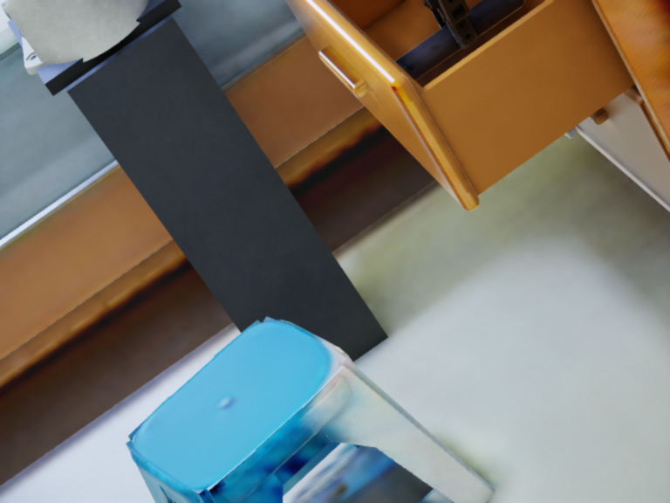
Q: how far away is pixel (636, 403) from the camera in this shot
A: Somewhere near 246 cm.
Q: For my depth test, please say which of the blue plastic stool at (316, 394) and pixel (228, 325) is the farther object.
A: Pixel (228, 325) lies farther out.
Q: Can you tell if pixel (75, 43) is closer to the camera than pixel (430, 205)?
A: Yes.
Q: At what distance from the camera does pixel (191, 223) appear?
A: The depth is 262 cm.
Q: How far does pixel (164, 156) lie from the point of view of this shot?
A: The camera is 258 cm from pixel (164, 156).
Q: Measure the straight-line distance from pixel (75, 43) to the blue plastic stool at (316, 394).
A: Approximately 48 cm.
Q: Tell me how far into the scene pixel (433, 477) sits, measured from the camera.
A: 243 cm from the camera.
